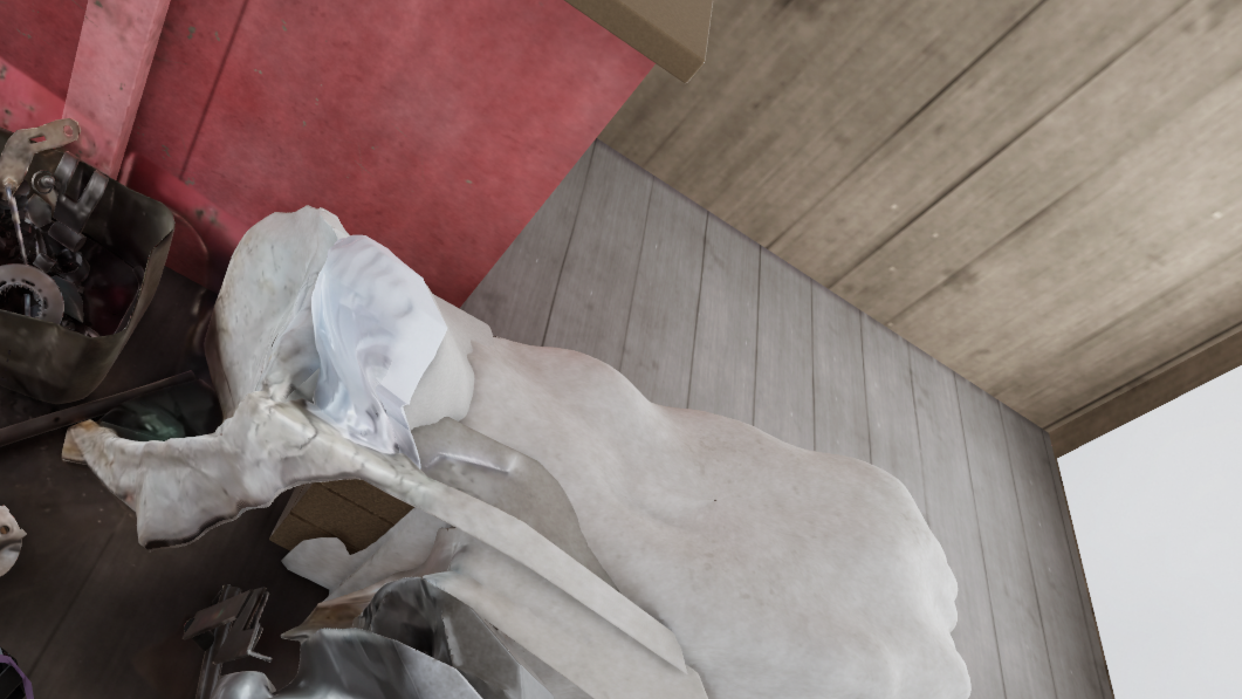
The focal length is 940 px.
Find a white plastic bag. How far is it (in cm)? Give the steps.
Pixel: (385, 343)
Edges: (355, 432), (391, 251)
Size in the image = √((391 − 355)² + (432 − 251)²) = 185 px
Actual size ≈ 18.6 cm
Depth = focal length × actual size ÷ size in the image = 940 × 18.6 ÷ 185 = 94.5 cm
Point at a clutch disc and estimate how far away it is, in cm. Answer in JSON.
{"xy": [45, 286], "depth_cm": 112.2}
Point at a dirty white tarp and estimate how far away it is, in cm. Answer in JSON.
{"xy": [694, 597], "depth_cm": 106.1}
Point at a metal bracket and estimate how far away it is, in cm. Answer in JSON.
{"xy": [7, 186], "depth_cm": 113.8}
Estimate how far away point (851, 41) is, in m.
1.891
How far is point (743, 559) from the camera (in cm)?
109.0
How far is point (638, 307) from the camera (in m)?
1.911
